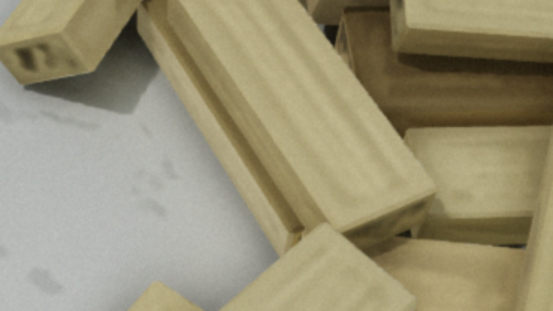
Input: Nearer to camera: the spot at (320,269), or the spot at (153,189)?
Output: the spot at (320,269)
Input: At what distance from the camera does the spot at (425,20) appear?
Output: about 0.169 m
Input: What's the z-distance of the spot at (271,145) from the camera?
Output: about 0.162 m
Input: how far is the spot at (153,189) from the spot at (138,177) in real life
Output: about 0.003 m
